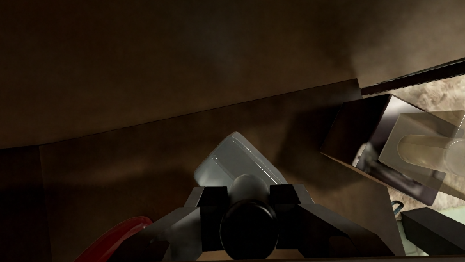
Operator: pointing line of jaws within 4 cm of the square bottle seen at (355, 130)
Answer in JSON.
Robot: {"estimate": false}
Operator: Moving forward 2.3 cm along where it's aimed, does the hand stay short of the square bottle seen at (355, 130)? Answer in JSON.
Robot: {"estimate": true}
